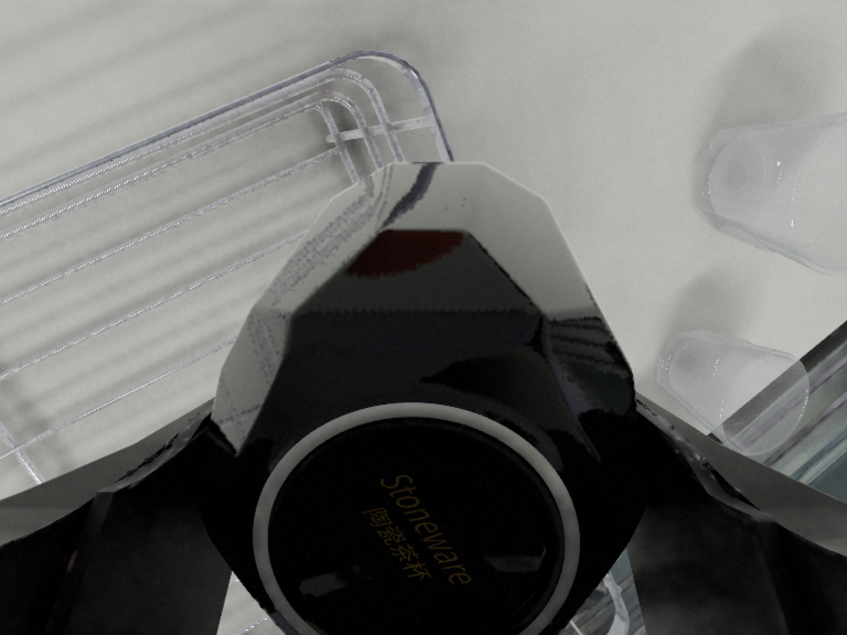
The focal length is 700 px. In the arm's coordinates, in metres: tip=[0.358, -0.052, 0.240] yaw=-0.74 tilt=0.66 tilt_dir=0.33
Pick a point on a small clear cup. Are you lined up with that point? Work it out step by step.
Small clear cup: at (757, 381)
Where the gripper would land, going straight down: (282, 217)
Gap right in the picture ≈ 0.279 m
Gap up in the picture ≈ -0.117 m
Picture right, in the arm's axes = (cos(yaw), sin(yaw)) = (cos(-0.74), sin(-0.74)) = (0.738, -0.674)
Picture up, in the arm's axes = (-sin(yaw), cos(yaw)) = (0.674, 0.738)
Move = gap right * picture right + gap up * picture up = 0.279 * (0.738, -0.674) + (-0.117) * (0.674, 0.738) = (0.127, -0.274) m
New position = tip + move = (0.358, -0.052) + (0.127, -0.274) = (0.485, -0.326) m
Length of the move = sqrt(0.127^2 + (-0.274)^2) = 0.302 m
Lined up (within 0.02 m)? 0.302 >= 0.02, so no
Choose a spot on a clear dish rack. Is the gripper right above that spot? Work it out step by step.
Clear dish rack: at (102, 167)
Where the gripper would land, going straight down: (282, 217)
Gap right in the picture ≈ -0.069 m
Gap up in the picture ≈ 0.034 m
Picture right, in the arm's axes = (cos(yaw), sin(yaw)) = (cos(-0.74), sin(-0.74)) = (0.738, -0.674)
Picture up, in the arm's axes = (-sin(yaw), cos(yaw)) = (0.674, 0.738)
Move = gap right * picture right + gap up * picture up = -0.069 * (0.738, -0.674) + 0.034 * (0.674, 0.738) = (-0.028, 0.072) m
New position = tip + move = (0.358, -0.052) + (-0.028, 0.072) = (0.330, 0.020) m
Length of the move = sqrt((-0.028)^2 + 0.072^2) = 0.077 m
Lined up (within 0.02 m)? 0.077 >= 0.02, so no
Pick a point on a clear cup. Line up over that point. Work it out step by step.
Clear cup: at (759, 180)
Where the gripper would land, going straight down: (282, 217)
Gap right in the picture ≈ 0.240 m
Gap up in the picture ≈ 0.012 m
Picture right, in the arm's axes = (cos(yaw), sin(yaw)) = (cos(-0.74), sin(-0.74)) = (0.738, -0.674)
Picture up, in the arm's axes = (-sin(yaw), cos(yaw)) = (0.674, 0.738)
Move = gap right * picture right + gap up * picture up = 0.240 * (0.738, -0.674) + 0.012 * (0.674, 0.738) = (0.185, -0.153) m
New position = tip + move = (0.358, -0.052) + (0.185, -0.153) = (0.543, -0.205) m
Length of the move = sqrt(0.185^2 + (-0.153)^2) = 0.240 m
Lined up already (within 0.02 m)? 0.240 >= 0.02, so no
